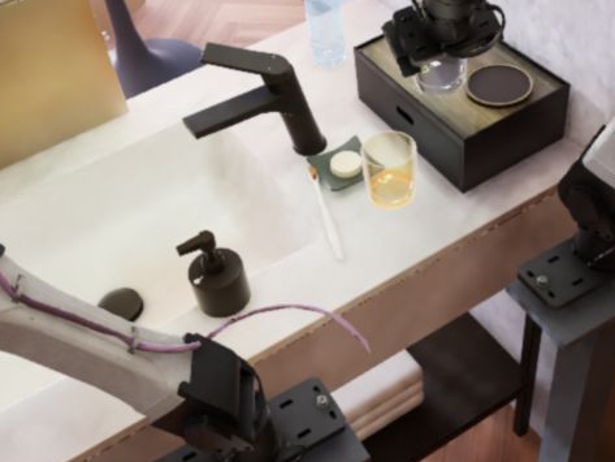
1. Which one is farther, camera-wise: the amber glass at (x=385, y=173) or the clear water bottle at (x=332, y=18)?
It would be the clear water bottle.
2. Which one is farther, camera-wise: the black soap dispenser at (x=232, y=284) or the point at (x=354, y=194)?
It would be the point at (x=354, y=194).
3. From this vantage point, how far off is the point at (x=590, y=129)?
I'd estimate 107.9 cm.
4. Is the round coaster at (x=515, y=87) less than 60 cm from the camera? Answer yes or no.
No.
